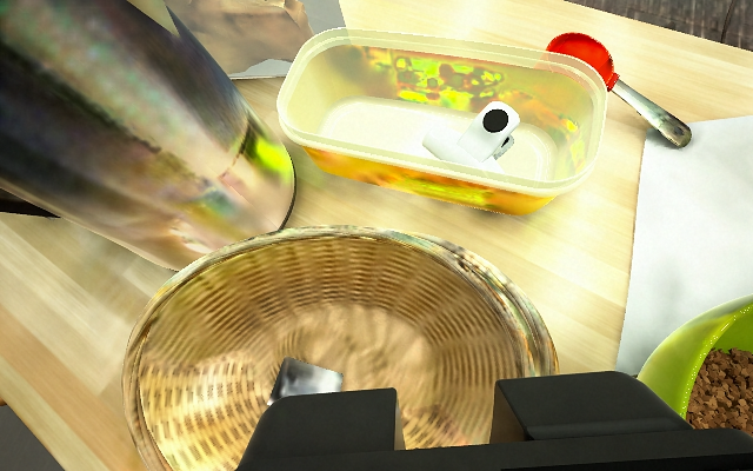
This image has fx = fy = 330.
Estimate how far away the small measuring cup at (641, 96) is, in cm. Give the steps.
Actual span ≈ 13.8 cm
Edges: (557, 35), (691, 132)
Span in pixels = √((691 − 557)² + (132 − 35)²) = 165 px
Depth = focal length × actual span ÷ span in pixels = 330 × 13.8 ÷ 165 = 27.6 cm
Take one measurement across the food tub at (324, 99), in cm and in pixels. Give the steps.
Actual span ≈ 23.8 cm
Edges: (281, 88), (600, 146)
Span in pixels = √((600 − 281)² + (146 − 88)²) = 324 px
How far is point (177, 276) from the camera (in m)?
0.182
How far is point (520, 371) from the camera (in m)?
0.166
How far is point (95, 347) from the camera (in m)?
0.267
